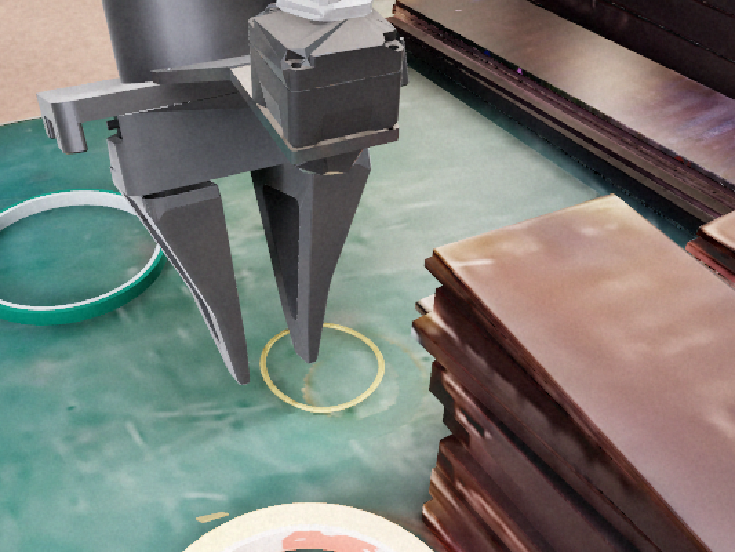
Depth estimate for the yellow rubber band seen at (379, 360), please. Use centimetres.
31.5 cm
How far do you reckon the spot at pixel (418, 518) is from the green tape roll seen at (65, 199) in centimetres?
22.1 cm
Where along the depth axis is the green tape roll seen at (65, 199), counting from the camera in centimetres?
38.3 cm
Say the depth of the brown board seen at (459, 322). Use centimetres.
22.5 cm
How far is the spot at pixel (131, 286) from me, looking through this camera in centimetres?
33.5 cm
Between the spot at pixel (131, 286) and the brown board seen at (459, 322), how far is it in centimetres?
16.2 cm
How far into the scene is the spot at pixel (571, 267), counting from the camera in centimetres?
22.8 cm
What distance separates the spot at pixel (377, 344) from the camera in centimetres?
32.5 cm
